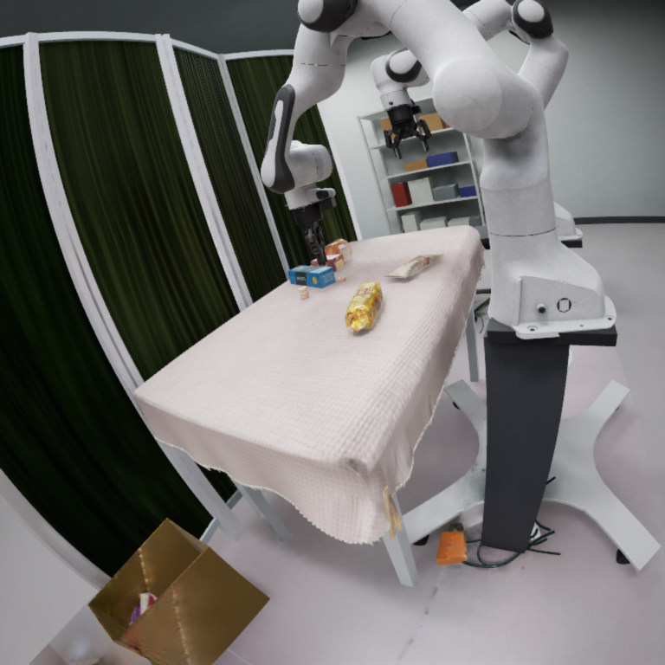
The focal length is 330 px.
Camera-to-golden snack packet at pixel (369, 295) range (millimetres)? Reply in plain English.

The z-distance from the camera to the golden snack packet at pixel (369, 295) is 659 mm.

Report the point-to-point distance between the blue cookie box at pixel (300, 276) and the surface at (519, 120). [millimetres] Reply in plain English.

The distance separating the blue cookie box at pixel (300, 276) and the surface at (519, 120) is roughly 803 mm.

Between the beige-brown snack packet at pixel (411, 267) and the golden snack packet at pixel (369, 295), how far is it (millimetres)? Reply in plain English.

A straight line from the golden snack packet at pixel (369, 295) to the beige-brown snack packet at pixel (411, 267) would be 230 mm long.

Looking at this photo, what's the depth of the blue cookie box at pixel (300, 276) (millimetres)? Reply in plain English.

From where the picture was taken, the blue cookie box at pixel (300, 276) is about 1035 mm away.

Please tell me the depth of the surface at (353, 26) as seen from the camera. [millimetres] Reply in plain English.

The distance from the camera to the surface at (353, 26) is 395 mm.

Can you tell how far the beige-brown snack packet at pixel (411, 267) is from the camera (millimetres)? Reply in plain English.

From the look of it, the beige-brown snack packet at pixel (411, 267) is 824 mm from the camera.

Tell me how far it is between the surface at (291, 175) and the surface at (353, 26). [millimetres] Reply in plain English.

As the crow flies, the surface at (291, 175) to the surface at (353, 26) is 353 mm.

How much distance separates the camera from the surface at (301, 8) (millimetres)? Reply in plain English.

In camera coordinates, the surface at (301, 8) has a depth of 360 mm.

